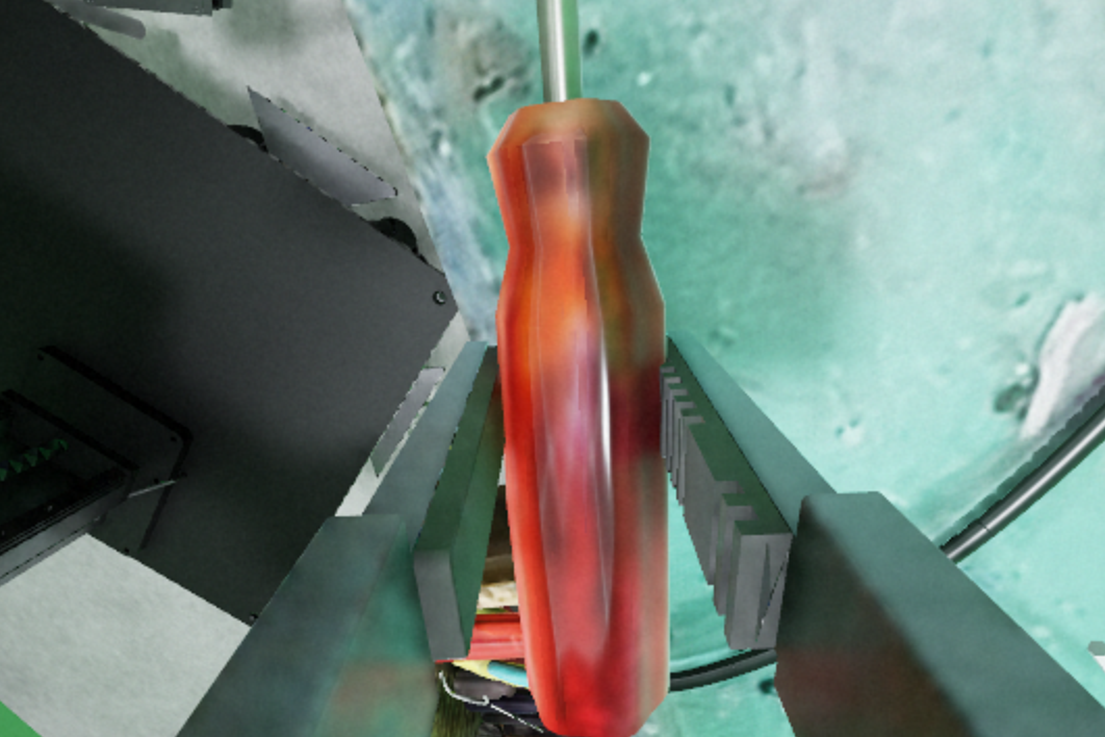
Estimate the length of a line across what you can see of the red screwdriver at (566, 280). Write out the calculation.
Real span ≈ 2.1 cm
Edge pixels: (501, 284), (656, 276)
Span in the image = √((656 - 501)² + (284 - 276)²) = 155 px
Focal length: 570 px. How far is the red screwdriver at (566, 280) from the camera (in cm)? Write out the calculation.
Distance = focal length · real span / span in the image = 570 · 2.1 / 155 = 7.7 cm
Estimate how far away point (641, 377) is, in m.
0.076
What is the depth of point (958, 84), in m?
0.110
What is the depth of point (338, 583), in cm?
3.5
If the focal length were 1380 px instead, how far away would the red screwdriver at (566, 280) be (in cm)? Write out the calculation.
Distance = focal length · real span / span in the image = 1380 · 2.1 / 155 = 18.7 cm
